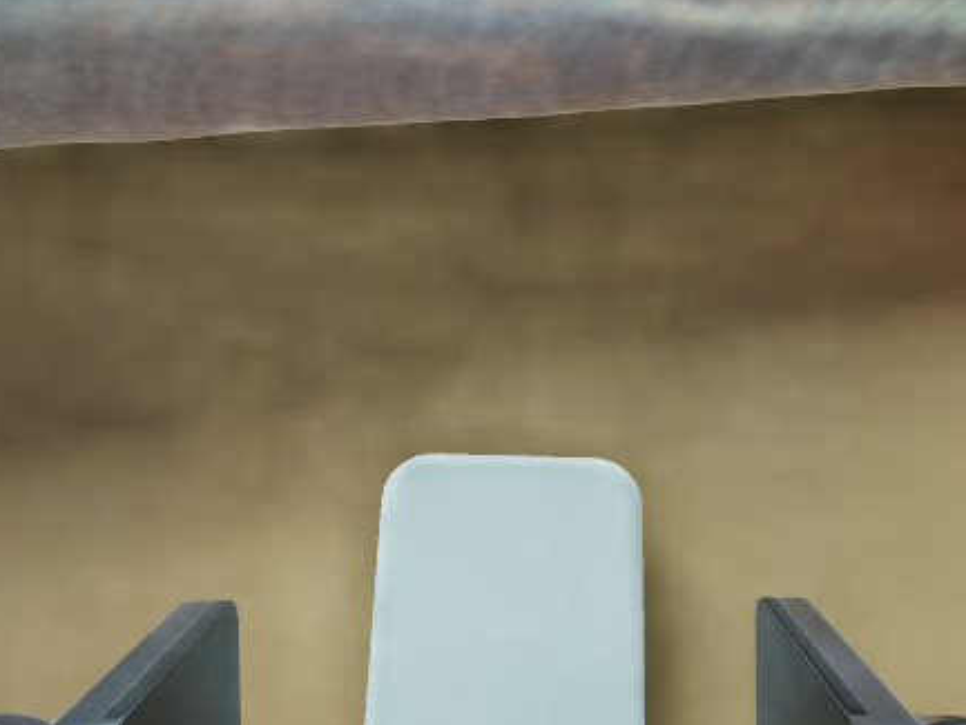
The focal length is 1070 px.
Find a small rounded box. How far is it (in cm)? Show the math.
Pixel: (554, 563)
Edge pixels: (373, 623), (642, 631)
Apparent span = sqrt((642 - 373)^2 + (631 - 623)^2) = 269 px
Real span: about 4.2 cm
Depth = focal length * real span / apparent span = 1070 * 4.2 / 269 = 16.7 cm
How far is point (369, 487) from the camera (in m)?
0.197
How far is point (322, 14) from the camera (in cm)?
17.3
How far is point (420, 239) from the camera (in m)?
0.214
